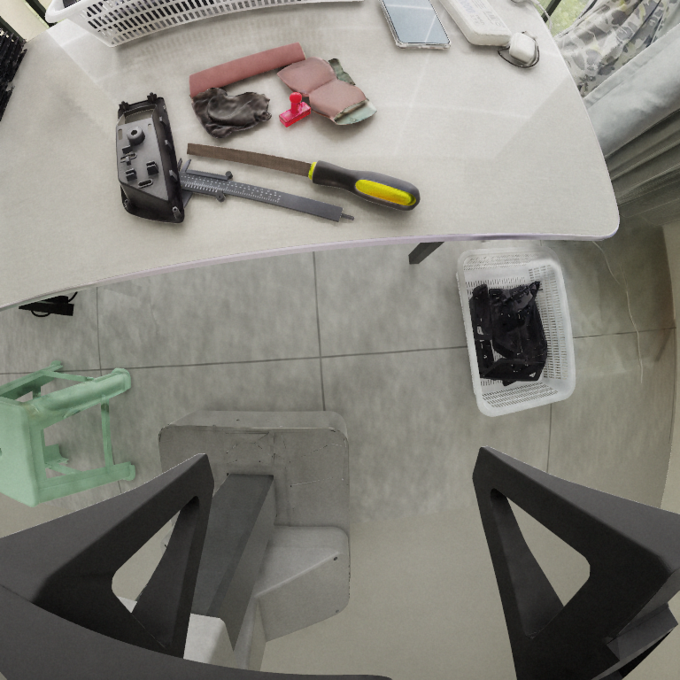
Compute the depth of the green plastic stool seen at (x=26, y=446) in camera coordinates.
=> 606 mm
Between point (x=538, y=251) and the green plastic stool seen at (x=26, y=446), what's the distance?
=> 1536 mm
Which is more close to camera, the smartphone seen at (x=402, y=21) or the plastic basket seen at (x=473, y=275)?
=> the smartphone
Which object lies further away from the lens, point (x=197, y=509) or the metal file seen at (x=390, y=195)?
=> the metal file seen at (x=390, y=195)
